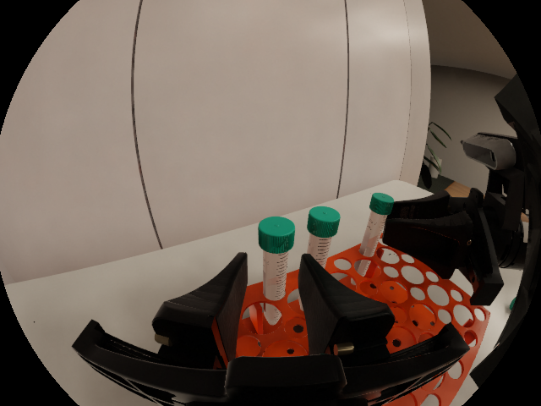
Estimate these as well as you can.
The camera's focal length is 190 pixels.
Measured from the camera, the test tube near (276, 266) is 117 mm away.
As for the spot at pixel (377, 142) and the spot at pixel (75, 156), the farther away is the spot at pixel (377, 142).
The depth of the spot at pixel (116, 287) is 180 mm.
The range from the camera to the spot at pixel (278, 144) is 330 mm.
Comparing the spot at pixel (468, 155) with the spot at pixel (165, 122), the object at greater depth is the spot at pixel (165, 122).
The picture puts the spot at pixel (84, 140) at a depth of 168 mm.
